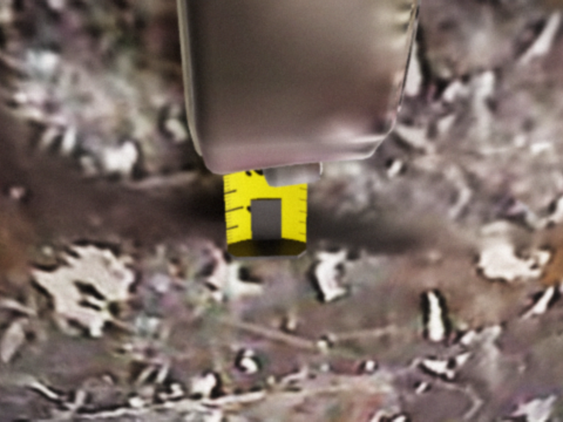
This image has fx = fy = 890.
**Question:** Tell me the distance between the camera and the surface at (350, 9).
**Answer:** 11 centimetres

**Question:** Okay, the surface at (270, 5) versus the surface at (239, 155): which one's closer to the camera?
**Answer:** The surface at (270, 5)

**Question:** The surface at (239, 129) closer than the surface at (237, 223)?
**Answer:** Yes

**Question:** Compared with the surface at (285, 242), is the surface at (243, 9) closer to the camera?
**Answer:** Yes

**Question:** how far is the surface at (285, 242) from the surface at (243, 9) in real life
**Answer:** 10 centimetres

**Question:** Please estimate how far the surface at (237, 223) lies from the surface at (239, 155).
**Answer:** 7 centimetres

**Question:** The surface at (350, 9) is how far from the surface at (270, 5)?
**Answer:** 1 centimetre

